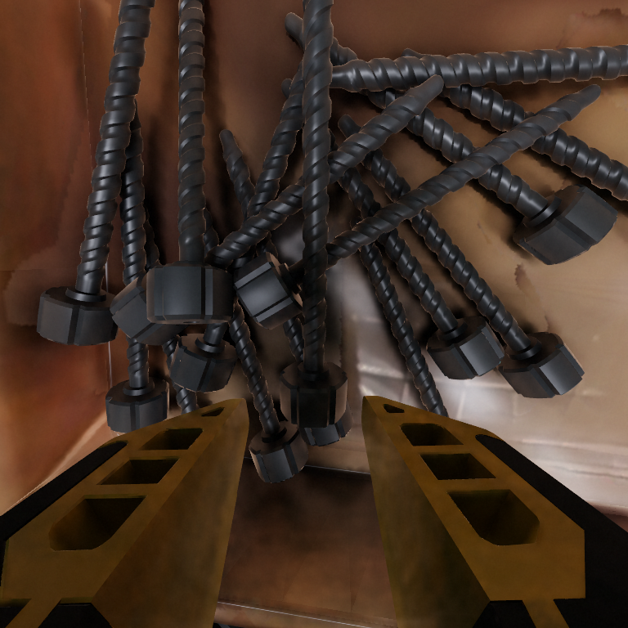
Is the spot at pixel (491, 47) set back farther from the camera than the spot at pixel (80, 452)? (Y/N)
N

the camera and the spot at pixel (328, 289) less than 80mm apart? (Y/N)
N

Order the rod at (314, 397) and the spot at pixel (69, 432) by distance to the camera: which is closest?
The rod at (314, 397)

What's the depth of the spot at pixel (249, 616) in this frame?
Around 92mm

